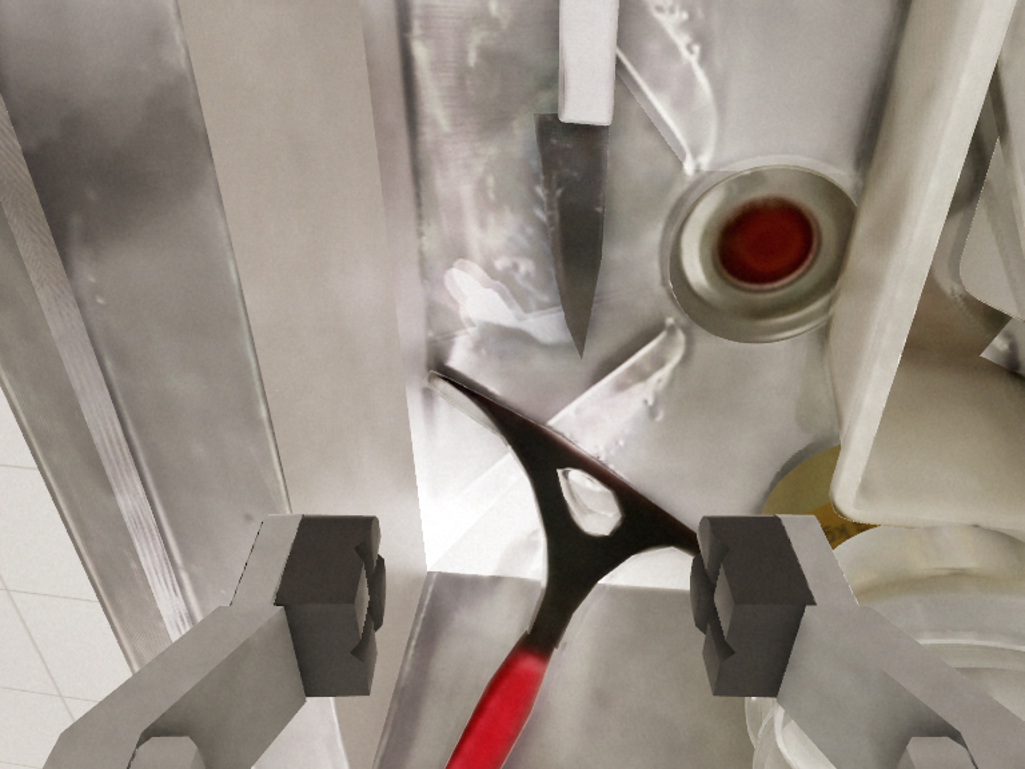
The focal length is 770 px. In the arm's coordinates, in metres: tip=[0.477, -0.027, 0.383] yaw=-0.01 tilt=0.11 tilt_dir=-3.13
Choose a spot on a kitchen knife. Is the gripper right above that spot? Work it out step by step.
Kitchen knife: at (571, 182)
Spot straight below the gripper: (593, 68)
Offset right in the image ≈ -0.007 m
Offset up in the image ≈ -0.059 m
Image right, in the arm's axes = (cos(yaw), sin(yaw)) = (cos(-0.01), sin(-0.01)) = (1.000, -0.010)
Image up, in the arm's axes = (-sin(yaw), cos(yaw)) = (0.010, 1.000)
Move = offset right × image right + offset up × image up = -0.007 × (1.000, -0.010) + (-0.059) × (0.010, 1.000) = (-0.008, -0.059) m
Target = tip + move = (0.477, -0.027) + (-0.008, -0.059) = (0.469, -0.086) m
Length of the move = √((-0.008)² + (-0.059)²) = 0.060 m
Lined up (within 0.02 m)? 0.060 ≥ 0.02, so no
